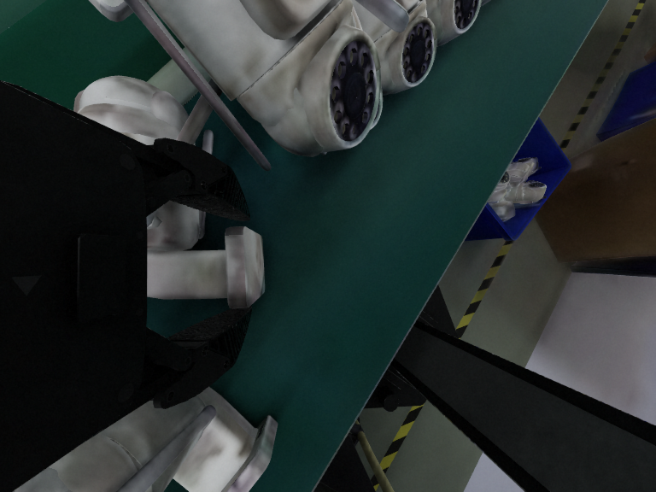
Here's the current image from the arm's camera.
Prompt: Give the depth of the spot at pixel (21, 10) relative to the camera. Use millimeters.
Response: about 216 mm

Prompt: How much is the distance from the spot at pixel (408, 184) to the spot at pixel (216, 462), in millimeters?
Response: about 357 mm

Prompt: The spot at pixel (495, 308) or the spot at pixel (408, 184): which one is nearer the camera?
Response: the spot at pixel (408, 184)

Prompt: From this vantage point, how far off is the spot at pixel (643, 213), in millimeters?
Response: about 922 mm

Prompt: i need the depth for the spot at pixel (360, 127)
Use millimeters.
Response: about 148 mm

